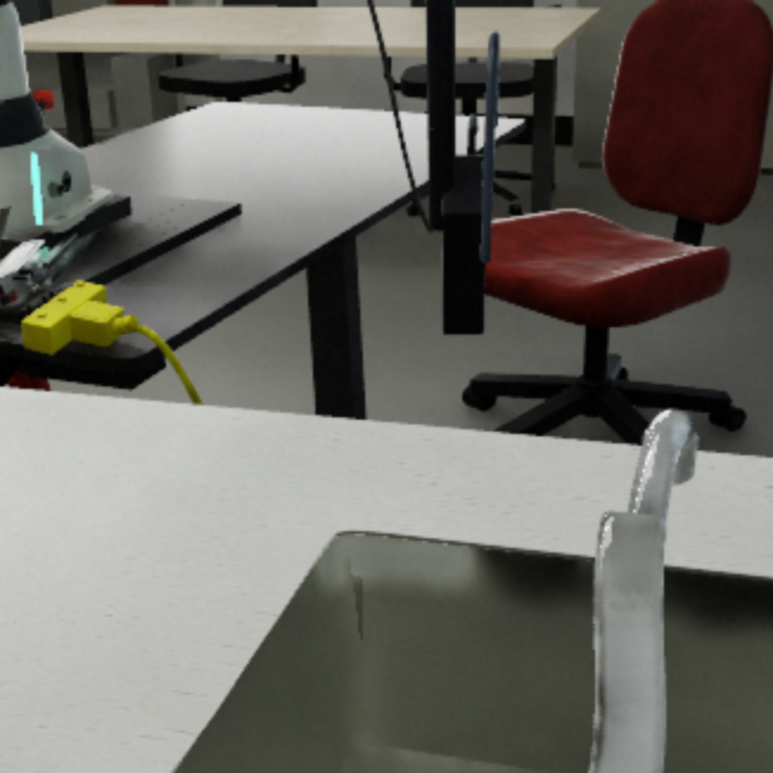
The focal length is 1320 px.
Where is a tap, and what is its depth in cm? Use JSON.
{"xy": [639, 729], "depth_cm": 40.3}
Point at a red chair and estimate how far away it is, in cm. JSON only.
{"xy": [646, 273], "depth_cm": 253.8}
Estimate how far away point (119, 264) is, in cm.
146.0
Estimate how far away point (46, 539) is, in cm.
75.9
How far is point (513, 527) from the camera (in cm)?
75.7
